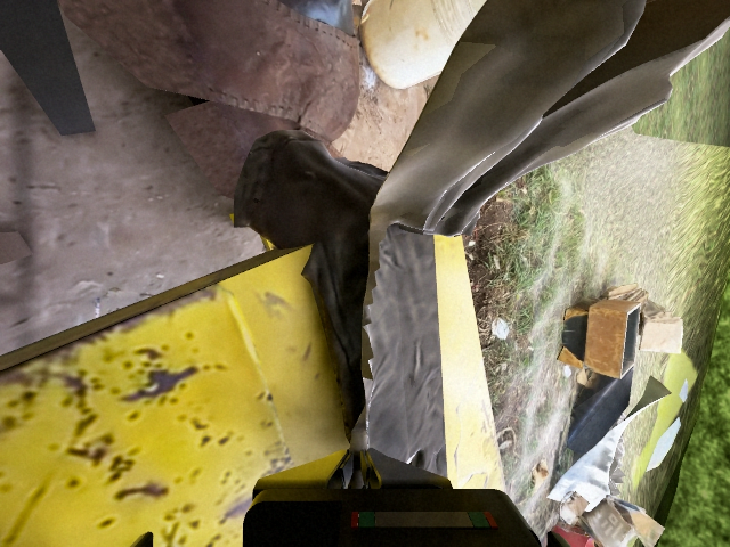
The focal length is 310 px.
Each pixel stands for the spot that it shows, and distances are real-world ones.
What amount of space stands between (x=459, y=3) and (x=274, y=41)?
544mm

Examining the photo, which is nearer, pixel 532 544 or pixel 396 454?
pixel 532 544

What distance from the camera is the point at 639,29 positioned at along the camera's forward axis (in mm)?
93

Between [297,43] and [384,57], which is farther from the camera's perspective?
[384,57]

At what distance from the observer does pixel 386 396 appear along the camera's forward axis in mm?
174

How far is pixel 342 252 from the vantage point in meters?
0.163

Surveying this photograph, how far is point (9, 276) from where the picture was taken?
446 mm

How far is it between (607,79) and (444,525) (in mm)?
137

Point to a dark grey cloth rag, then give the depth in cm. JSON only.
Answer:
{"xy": [521, 58], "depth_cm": 4.5}

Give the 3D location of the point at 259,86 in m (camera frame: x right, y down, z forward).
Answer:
(-0.159, -0.283, 0.469)

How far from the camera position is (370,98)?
41.35 inches

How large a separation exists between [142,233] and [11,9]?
386mm

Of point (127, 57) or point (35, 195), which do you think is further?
point (35, 195)

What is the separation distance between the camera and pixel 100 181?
0.493 m

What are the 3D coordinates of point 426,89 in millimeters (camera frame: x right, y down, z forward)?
(236, -714, 1204)

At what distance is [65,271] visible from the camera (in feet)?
1.579

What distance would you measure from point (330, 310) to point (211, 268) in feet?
1.728

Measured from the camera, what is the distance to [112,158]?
19.61 inches
